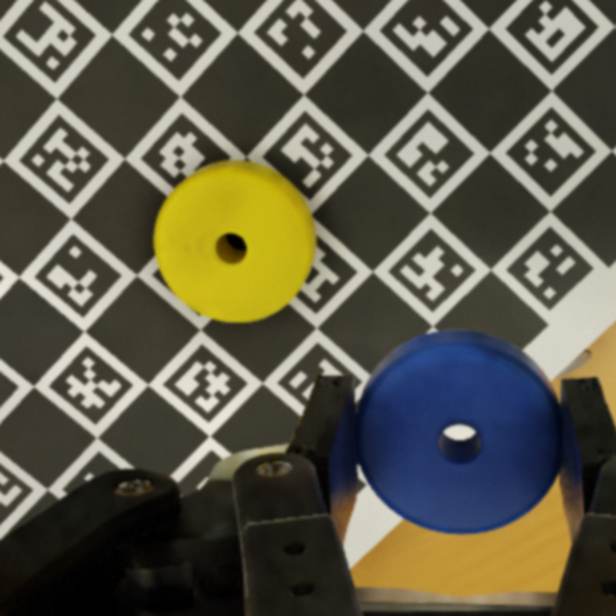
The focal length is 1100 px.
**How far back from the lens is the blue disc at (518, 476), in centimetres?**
~20.0 centimetres.

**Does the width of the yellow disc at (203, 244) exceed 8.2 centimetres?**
No.

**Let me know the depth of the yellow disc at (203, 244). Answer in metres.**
~0.253 metres.

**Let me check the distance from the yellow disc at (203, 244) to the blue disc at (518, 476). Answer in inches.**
~3.8 inches.

